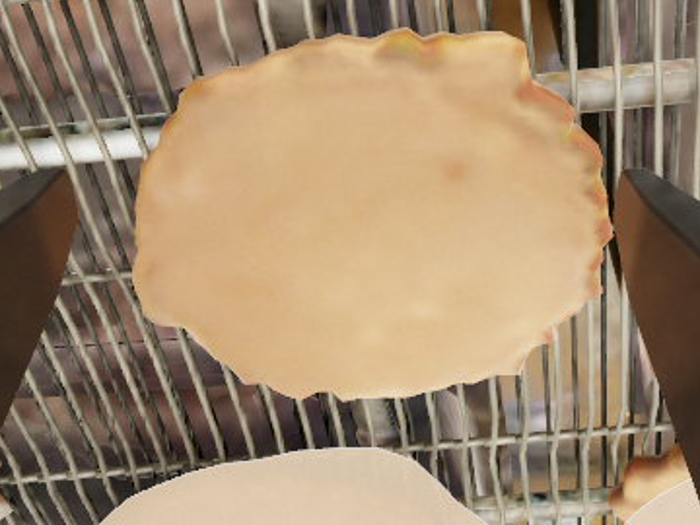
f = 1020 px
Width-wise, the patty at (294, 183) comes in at 8.8 cm.
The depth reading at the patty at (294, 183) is 18.5 cm.
